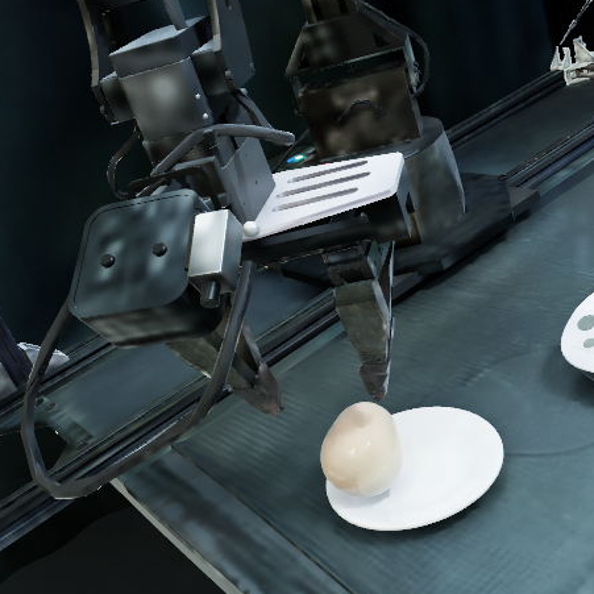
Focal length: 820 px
Question: 82 millimeters wide hole, the brown egg seen at 354,436 pass or not
True or false?
Answer: True

